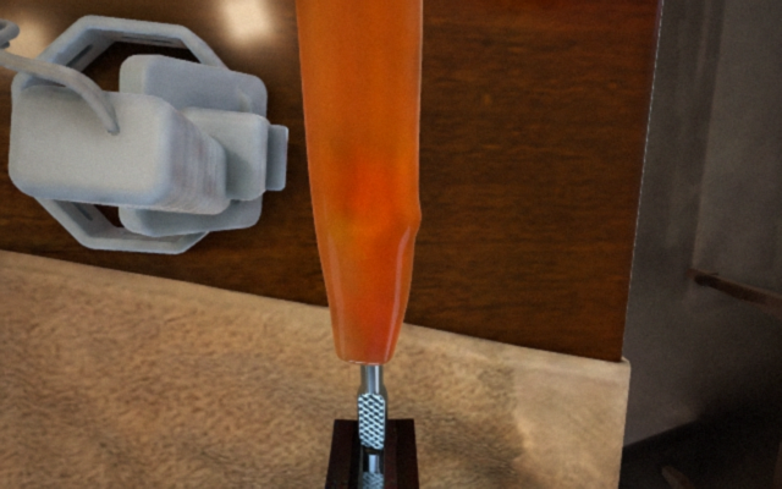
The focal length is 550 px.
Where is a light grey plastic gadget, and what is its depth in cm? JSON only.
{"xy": [172, 155], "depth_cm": 13.4}
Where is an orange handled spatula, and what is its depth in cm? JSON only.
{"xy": [381, 76], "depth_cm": 8.1}
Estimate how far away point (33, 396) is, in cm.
25.3
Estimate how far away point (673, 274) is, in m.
1.142
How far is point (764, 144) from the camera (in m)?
1.110
